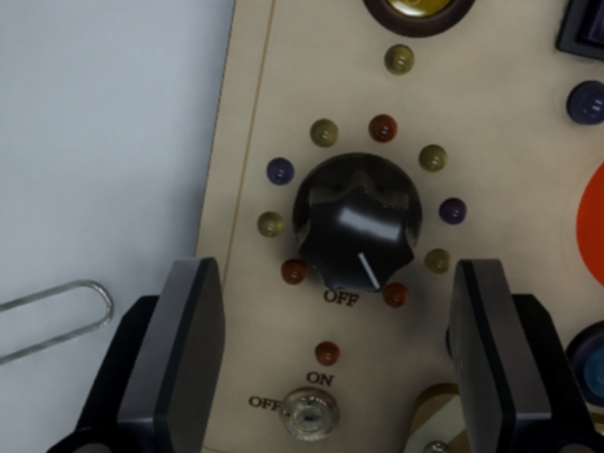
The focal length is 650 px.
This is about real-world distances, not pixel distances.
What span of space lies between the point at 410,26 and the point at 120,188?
0.09 metres

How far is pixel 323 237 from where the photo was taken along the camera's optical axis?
0.12 m

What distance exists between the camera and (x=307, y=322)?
0.15 m

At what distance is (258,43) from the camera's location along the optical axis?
0.12 meters

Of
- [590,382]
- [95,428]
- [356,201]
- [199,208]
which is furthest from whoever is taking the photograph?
[199,208]

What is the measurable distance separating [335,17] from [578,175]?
0.191ft

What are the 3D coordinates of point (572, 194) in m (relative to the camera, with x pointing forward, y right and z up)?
(0.130, 0.056, 0.007)

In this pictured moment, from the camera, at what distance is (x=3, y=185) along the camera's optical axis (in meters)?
0.17

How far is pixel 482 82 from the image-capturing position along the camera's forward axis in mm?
124

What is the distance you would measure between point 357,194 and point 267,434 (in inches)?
2.81

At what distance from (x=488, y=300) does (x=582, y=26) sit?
0.186 ft

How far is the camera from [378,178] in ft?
0.41

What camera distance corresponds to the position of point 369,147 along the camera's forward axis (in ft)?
0.43

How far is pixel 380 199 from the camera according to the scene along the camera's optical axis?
11.9 cm

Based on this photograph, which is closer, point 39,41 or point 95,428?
point 95,428

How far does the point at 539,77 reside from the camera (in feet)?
0.40

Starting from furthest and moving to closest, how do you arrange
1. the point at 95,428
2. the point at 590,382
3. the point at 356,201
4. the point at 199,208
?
the point at 199,208, the point at 590,382, the point at 356,201, the point at 95,428

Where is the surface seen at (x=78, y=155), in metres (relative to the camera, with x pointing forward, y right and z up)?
(0.166, -0.056, 0.018)

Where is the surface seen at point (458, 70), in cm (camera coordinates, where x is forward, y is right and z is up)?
(12.3, 3.0, 3.0)

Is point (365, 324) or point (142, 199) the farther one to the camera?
point (142, 199)

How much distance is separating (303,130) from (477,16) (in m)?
0.04

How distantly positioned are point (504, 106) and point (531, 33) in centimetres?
1.4

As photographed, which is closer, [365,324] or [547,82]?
[547,82]
